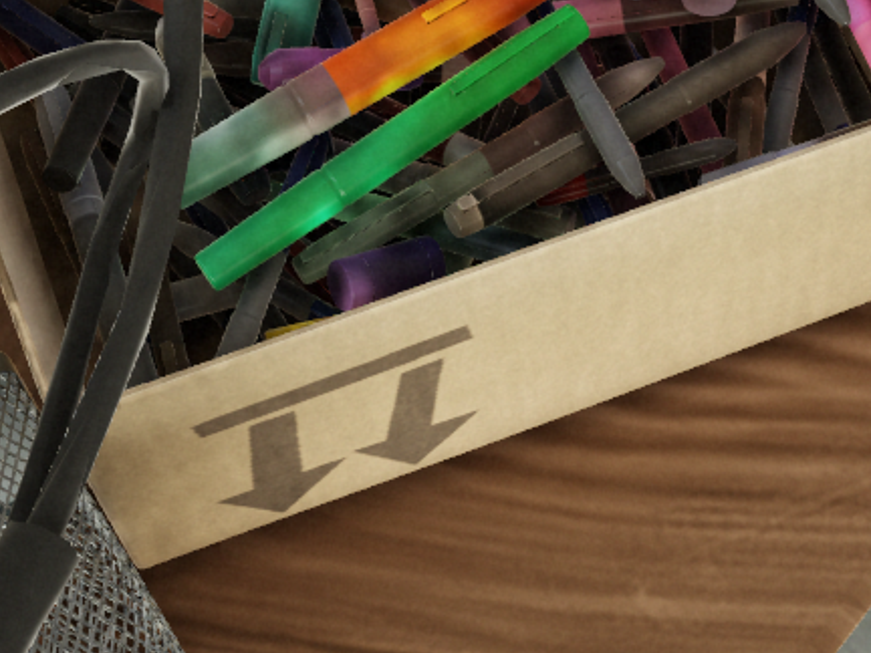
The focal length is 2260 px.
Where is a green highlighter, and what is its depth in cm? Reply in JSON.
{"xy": [259, 232], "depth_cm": 53.3}
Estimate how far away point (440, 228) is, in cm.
56.5
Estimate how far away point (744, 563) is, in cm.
56.3
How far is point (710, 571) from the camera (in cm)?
56.3
